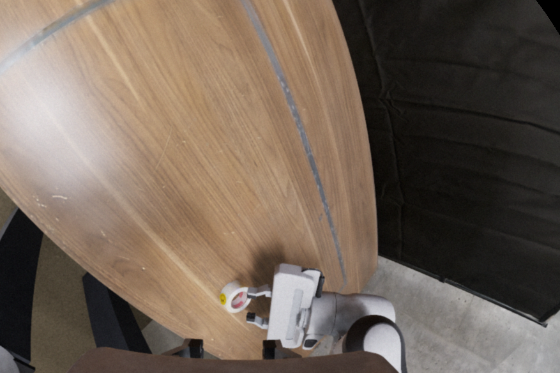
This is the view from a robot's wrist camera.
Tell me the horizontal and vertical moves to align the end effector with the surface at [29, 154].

10.2 in to the left, 7.5 in up.

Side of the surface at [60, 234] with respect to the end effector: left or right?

Left.

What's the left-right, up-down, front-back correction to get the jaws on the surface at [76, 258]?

9.2 in to the left, 2.0 in up, 4.6 in forward.

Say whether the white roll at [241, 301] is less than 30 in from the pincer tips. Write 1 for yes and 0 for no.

1

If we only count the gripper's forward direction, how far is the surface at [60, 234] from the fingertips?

Roughly 3.6 in.

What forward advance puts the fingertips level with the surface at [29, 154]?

Roughly 1.4 in.

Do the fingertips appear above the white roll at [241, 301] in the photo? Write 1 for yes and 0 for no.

0.

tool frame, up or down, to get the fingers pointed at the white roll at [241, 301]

Down.

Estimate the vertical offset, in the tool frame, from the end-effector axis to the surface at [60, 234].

3.4 in up.

